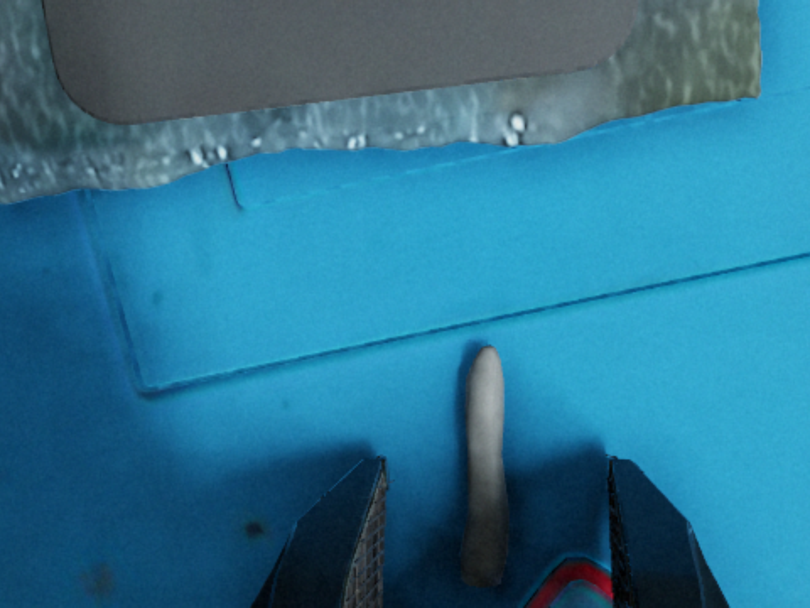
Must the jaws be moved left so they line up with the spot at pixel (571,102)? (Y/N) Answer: N
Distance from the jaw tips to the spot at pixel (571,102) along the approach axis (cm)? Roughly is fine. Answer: Around 2 cm
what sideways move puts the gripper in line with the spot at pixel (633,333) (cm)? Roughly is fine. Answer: Right by 2 cm
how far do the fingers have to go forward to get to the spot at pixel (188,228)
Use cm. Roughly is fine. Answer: Around 2 cm
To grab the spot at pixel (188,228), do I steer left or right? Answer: Left
